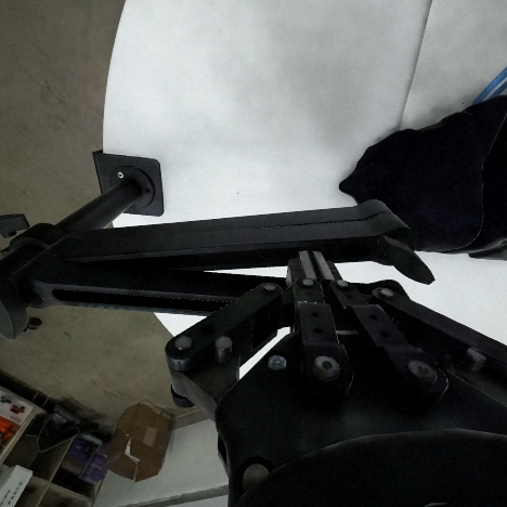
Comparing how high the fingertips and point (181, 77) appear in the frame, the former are lower.
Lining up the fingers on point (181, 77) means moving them 0.115 meters to the left and 0.122 meters up.
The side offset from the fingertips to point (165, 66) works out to 0.132 meters to the left.
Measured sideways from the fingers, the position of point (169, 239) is 0.090 meters to the left.
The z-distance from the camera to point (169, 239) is 0.185 meters.
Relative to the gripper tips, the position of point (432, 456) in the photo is lower.
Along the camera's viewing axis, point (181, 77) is 0.300 meters out.
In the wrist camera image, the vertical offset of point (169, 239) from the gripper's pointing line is 0.009 meters up.
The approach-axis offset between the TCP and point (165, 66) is 0.213 meters.
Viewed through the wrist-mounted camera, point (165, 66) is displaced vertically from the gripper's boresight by 0.132 meters up.
